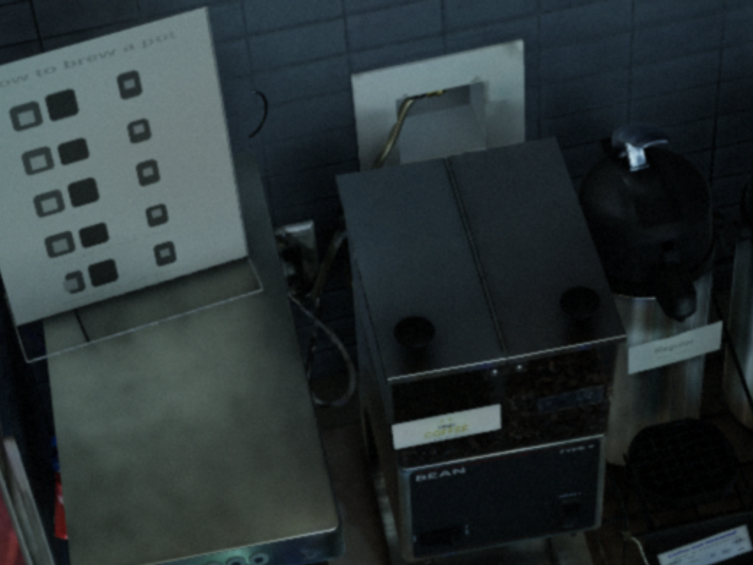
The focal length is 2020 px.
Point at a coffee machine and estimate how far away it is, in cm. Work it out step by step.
Location: (509, 308)
Opposite edges: (462, 154), (514, 449)
Apparent size = sqrt((514 - 462)^2 + (449 - 154)^2) = 300 px
Real size: about 29.4 cm
Depth = focal length * real size / apparent size = 2020 * 29.4 / 300 = 198.0 cm
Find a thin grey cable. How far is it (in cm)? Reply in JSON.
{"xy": [312, 347], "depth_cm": 223.0}
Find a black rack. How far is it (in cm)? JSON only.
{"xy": [721, 538], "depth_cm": 207.8}
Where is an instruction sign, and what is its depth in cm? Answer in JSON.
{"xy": [165, 234], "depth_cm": 178.5}
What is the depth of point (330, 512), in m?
1.645
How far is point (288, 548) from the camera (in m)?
1.640
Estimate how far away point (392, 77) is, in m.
2.047
